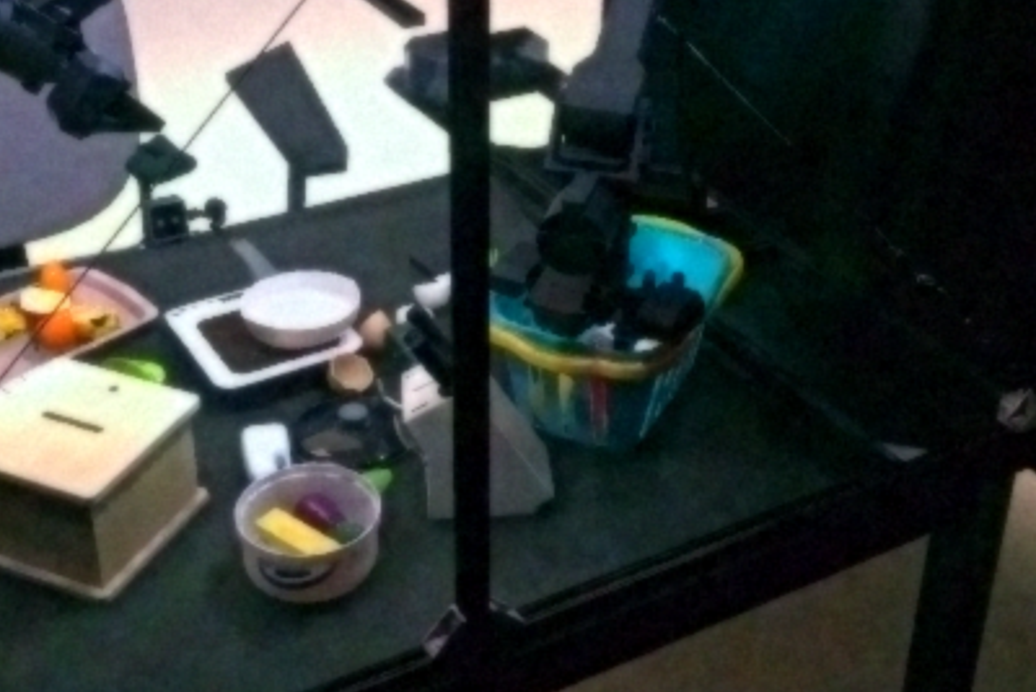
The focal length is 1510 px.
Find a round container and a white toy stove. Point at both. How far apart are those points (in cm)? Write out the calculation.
Round container: pixel (293, 587), depth ≈ 115.7 cm
White toy stove: pixel (211, 330), depth ≈ 149.5 cm
Offset in the image plane ≈ 21.6 cm
Depth offset = 149.5 - 115.7 = 33.8 cm
Total distance = √(offset in the image plane² + depth offset²) = √(21.6² + 33.8²) = 40.1 cm
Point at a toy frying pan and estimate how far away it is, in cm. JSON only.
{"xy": [283, 307], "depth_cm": 152.6}
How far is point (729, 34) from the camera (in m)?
1.75
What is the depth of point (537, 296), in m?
1.26
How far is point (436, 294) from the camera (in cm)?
157.7
